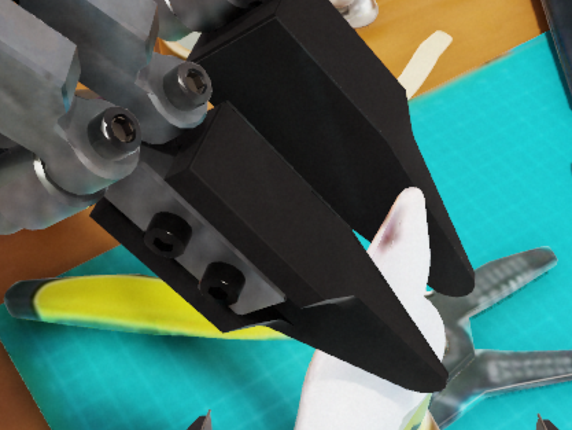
[request] Which one is deeper in the image, the small cream strip at (x=431, y=48) or the spot at (x=36, y=334)? Reply in plain English.
[reply] The small cream strip at (x=431, y=48), by depth.
[request] Which one is deeper in the image, the spot at (x=320, y=21) or the spot at (x=13, y=116)? Reply in plain English.
[reply] The spot at (x=320, y=21), by depth.
[request] i need the depth for the spot at (x=543, y=206)
Reply in plain English.
[reply] That's 339 mm.
[request] The spot at (x=320, y=21) is how far from the small cream strip at (x=431, y=48)? Reply in plain English.
[reply] Around 255 mm, point to point.
[request] Please report the distance between the lens and the spot at (x=475, y=199). Reply in plain English.
[reply] I'd say 342 mm.
[request] Based on this photo, what's the distance between the spot at (x=475, y=199) and the spot at (x=188, y=331)? Reply in plain English.
[reply] Roughly 106 mm.
[request] Kindly provide the distance between the spot at (x=36, y=334) and the spot at (x=281, y=345). Reply in plain English.
[reply] About 74 mm, straight-line.
